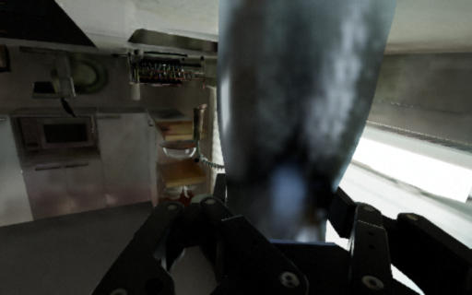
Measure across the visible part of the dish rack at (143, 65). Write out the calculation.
Physical span ≈ 39.3 cm
Opposite edges: (130, 66), (203, 72)
Span in the image = √((203 - 130)² + (72 - 66)²) = 73 px
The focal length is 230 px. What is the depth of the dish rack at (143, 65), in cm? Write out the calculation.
Depth = focal length · physical span / span in the image = 230 · 39.3 / 73 = 123.8 cm
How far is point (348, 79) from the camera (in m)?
0.091
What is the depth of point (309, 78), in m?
0.089
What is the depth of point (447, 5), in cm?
18.6
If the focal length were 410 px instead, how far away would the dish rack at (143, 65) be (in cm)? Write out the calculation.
Depth = focal length · physical span / span in the image = 410 · 39.3 / 73 = 220.7 cm
